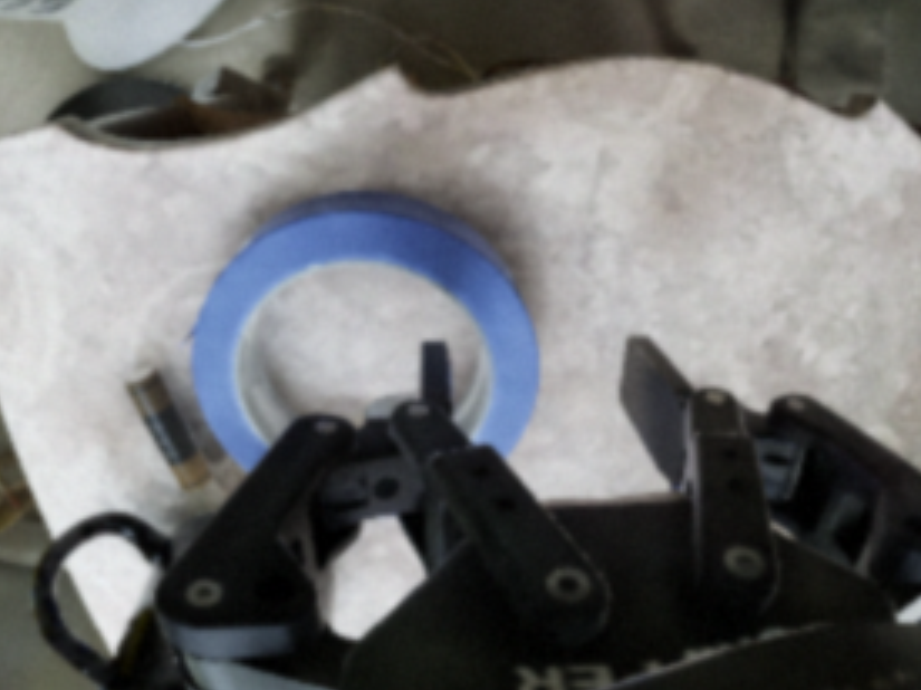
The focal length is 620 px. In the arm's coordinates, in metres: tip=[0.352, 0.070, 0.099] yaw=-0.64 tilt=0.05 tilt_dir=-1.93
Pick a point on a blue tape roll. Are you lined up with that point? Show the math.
Blue tape roll: pixel (269, 266)
Spot straight below the gripper: (528, 351)
Offset right in the image ≈ -0.075 m
Offset up in the image ≈ 0.028 m
Image right, in the arm's axes = (cos(yaw), sin(yaw)) = (cos(-0.64), sin(-0.64)) = (0.802, -0.597)
Image up, in the arm's axes = (-sin(yaw), cos(yaw)) = (0.597, 0.802)
Move = offset right * image right + offset up * image up = -0.075 * (0.802, -0.597) + 0.028 * (0.597, 0.802) = (-0.043, 0.067) m
Target = tip + move = (0.352, 0.070) + (-0.043, 0.067) = (0.309, 0.137) m
Distance to move = sqrt((-0.043)^2 + 0.067^2) = 0.080 m
Lined up (within 0.02 m)? 0.080 >= 0.02, so no
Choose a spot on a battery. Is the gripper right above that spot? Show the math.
Battery: pixel (199, 473)
Spot straight below the gripper: (528, 351)
Offset right in the image ≈ -0.116 m
Offset up in the image ≈ -0.057 m
Image right, in the arm's axes = (cos(yaw), sin(yaw)) = (cos(-0.64), sin(-0.64)) = (0.802, -0.597)
Image up, in the arm's axes = (-sin(yaw), cos(yaw)) = (0.597, 0.802)
Move = offset right * image right + offset up * image up = -0.116 * (0.802, -0.597) + (-0.057) * (0.597, 0.802) = (-0.127, 0.024) m
Target = tip + move = (0.352, 0.070) + (-0.127, 0.024) = (0.225, 0.094) m
Distance to move = sqrt((-0.127)^2 + 0.024^2) = 0.129 m
Lined up (within 0.02 m)? 0.129 >= 0.02, so no
